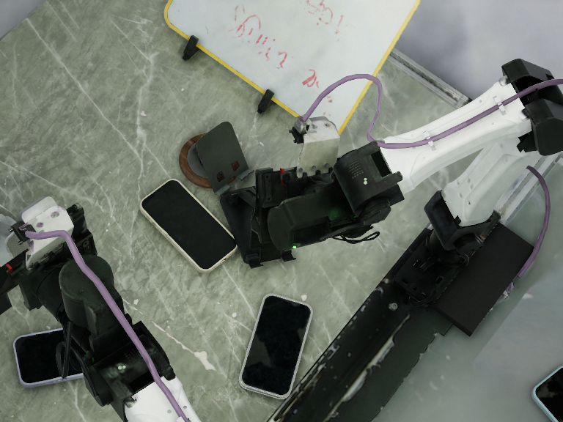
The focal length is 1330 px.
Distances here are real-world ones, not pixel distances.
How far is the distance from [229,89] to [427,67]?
34.9 cm

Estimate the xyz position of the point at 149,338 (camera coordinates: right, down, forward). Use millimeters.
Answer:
(-144, 140, 1453)

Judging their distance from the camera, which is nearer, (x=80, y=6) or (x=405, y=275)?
(x=405, y=275)

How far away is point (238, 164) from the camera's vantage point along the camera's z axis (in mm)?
2032

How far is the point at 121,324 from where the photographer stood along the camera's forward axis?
142.9 cm

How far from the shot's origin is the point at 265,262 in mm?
1971

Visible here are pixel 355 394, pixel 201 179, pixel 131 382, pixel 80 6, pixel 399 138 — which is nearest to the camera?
pixel 131 382

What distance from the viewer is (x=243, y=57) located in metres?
2.08

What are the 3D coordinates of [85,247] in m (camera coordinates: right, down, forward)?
(-0.230, 0.043, 1.558)

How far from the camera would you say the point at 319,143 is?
1.76m

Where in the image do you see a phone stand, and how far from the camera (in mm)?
(206,166), 1979 mm

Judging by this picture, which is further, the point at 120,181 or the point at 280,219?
the point at 120,181

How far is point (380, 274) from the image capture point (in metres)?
1.99

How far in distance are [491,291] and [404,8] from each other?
17.28 inches

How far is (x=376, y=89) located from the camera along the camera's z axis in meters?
2.14

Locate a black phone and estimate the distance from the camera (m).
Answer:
[281,327], 1.913 m

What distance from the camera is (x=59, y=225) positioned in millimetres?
1443

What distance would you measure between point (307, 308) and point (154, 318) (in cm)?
22.2

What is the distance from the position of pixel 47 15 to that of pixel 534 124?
2.905 feet
